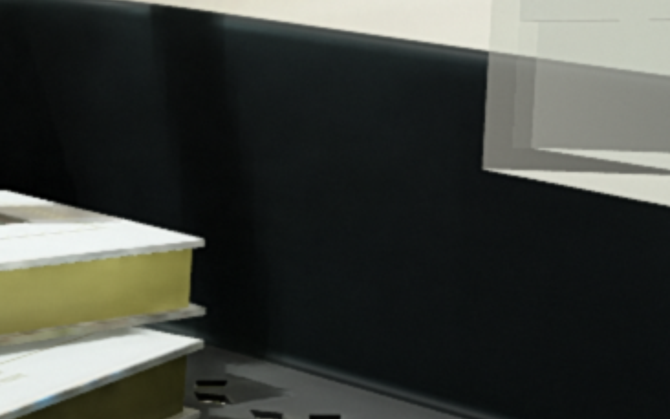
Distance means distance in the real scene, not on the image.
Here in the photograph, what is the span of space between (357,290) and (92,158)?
77 mm

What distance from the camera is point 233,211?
390mm

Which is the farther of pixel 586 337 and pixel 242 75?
pixel 242 75

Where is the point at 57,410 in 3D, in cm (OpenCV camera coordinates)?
(-4.4, 3.2, 29.8)

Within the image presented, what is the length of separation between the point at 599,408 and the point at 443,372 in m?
0.034

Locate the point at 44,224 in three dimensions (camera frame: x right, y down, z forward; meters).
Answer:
(-0.055, 0.003, 0.358)

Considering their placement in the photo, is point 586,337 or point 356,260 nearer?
point 586,337

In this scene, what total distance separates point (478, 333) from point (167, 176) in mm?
84

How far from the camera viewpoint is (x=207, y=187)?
15.52 inches

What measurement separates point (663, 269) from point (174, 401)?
8.7 cm

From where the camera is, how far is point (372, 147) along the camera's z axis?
36.5cm

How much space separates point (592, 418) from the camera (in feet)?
1.109

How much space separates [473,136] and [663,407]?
60 millimetres

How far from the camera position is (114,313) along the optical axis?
34.1cm

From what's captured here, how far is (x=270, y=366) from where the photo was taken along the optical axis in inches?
14.93

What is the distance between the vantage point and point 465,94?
35.0 centimetres

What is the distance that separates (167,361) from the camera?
32.8 centimetres

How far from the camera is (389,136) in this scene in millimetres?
362

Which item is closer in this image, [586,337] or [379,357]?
[586,337]

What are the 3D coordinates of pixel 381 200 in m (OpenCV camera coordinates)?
(0.009, -0.002, 0.365)
